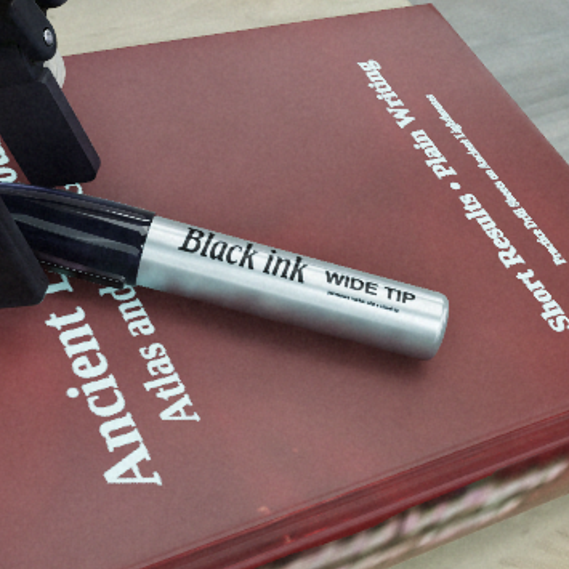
The marker at (207, 271) has a depth from the camera of 12.4 inches.
In camera coordinates, pixel (552, 380) has a depth of 13.3 inches.
The depth of pixel (205, 334) is 12.7 inches.
In the comparison between pixel (379, 374) and pixel (0, 238), the closer to the camera is pixel (0, 238).
The camera depth at pixel (270, 284) is 12.4 inches.
The distance from the camera to pixel (140, 382) is 12.1 inches.
Between pixel (379, 374) and the marker at (207, 271), the distance is 2.3 inches.
The direct distance between pixel (207, 356) and pixel (140, 382) works out to 0.8 inches.
